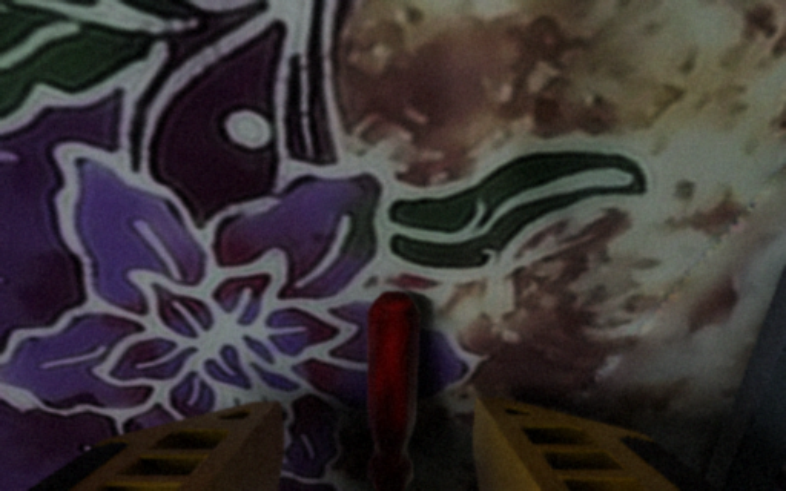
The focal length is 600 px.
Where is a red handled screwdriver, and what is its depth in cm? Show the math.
Position in the image: (386, 367)
Opposite edges: (368, 391), (416, 391)
Apparent size = 416 - 368 = 48 px
Real size ~ 1.0 cm
Depth = focal length * real size / apparent size = 600 * 1.0 / 48 = 12.5 cm
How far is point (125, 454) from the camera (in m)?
0.10
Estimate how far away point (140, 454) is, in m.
0.10
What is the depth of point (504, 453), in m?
0.10
